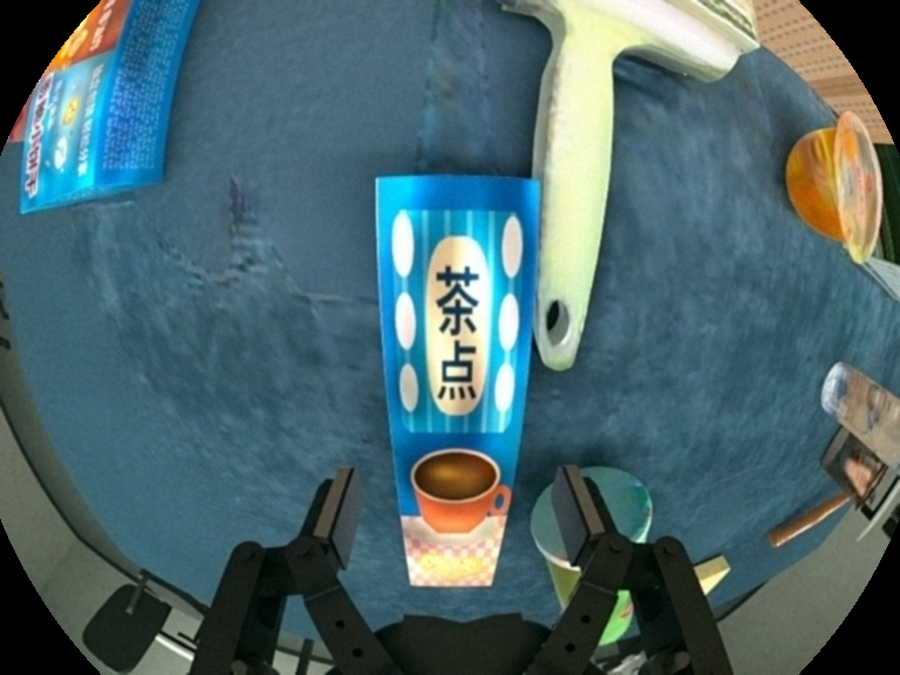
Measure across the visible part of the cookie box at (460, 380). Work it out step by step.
Actual span: about 5.1 cm
Edges: (385, 380), (527, 380)
Span in pixels = 527 - 385 = 142 px
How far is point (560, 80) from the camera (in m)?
0.093
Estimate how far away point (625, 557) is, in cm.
7.6
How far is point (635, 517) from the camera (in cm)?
14.3
